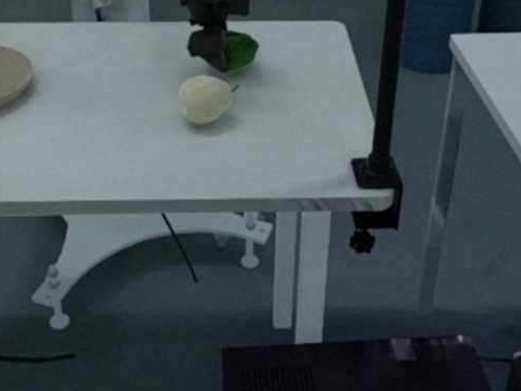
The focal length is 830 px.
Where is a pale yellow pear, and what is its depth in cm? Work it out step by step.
Pixel: (204, 108)
Endpoints: (179, 91), (227, 107)
Size in pixels = √((227 − 179)² + (107 − 91)²) = 51 px
True size ≈ 8.0 cm
Depth = focal length × true size / size in pixels = 830 × 8.0 / 51 = 130.2 cm
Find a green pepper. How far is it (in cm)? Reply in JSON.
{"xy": [242, 49], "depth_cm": 145.1}
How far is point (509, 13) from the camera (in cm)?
301.9
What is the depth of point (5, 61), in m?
1.49
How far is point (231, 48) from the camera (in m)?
1.44
